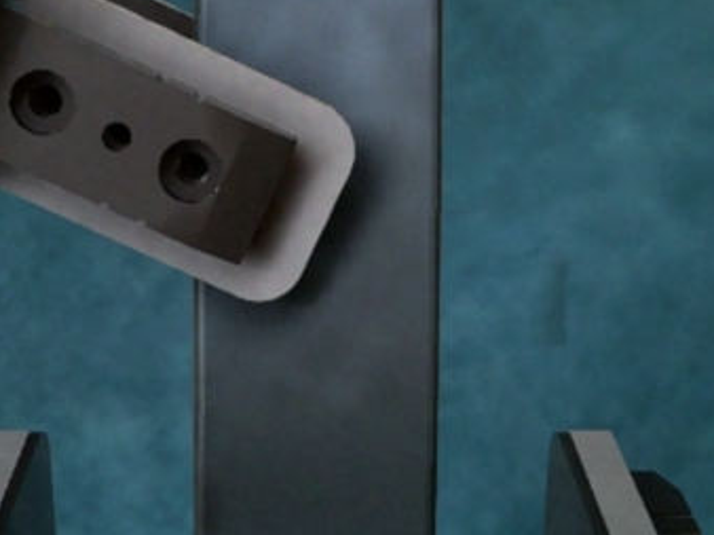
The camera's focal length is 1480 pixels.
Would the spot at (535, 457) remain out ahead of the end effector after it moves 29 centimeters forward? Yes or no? No.
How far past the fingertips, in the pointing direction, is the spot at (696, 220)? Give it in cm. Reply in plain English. Approx. 14.2 centimeters.
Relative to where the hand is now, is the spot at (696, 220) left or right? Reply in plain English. Right.
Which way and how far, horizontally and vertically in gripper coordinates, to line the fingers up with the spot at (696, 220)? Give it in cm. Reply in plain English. The in-plane displacement from the gripper axis to the spot at (696, 220) amounts to 8.6 centimeters to the right and 1.1 centimeters down.
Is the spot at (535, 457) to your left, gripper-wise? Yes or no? No.
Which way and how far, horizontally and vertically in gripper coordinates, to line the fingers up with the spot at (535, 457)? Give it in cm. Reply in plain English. It's 5.3 centimeters to the right and 6.4 centimeters down in the gripper's frame.
